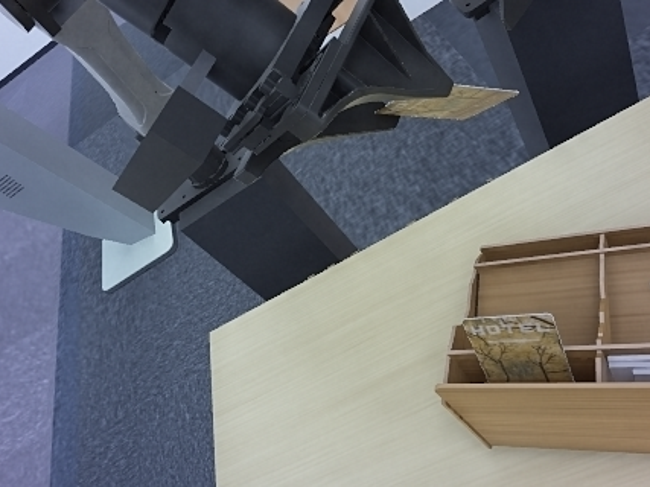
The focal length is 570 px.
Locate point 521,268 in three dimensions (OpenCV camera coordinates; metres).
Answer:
(0.152, 0.020, 0.442)

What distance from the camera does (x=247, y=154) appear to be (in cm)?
35.1

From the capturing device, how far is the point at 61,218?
2075mm

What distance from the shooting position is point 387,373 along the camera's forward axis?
51.8cm

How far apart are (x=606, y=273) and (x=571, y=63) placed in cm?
45.8

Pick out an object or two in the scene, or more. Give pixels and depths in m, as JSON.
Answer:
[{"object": "card", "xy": [463, 102], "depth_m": 0.388}]

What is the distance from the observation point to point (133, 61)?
1.983ft

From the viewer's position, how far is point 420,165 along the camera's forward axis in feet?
5.646

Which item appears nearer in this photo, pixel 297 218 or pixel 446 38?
pixel 297 218

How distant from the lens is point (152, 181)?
27.8cm

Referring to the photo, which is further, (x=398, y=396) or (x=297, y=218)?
(x=297, y=218)

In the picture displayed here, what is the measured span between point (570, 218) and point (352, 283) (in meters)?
0.220

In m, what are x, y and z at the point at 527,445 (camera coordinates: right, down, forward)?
(0.148, 0.147, 0.416)

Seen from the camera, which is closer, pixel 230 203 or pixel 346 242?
pixel 230 203

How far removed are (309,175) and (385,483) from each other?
1575 mm

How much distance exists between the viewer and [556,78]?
30.31 inches

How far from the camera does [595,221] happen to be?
49.4cm

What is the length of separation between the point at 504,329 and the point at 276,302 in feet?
1.112
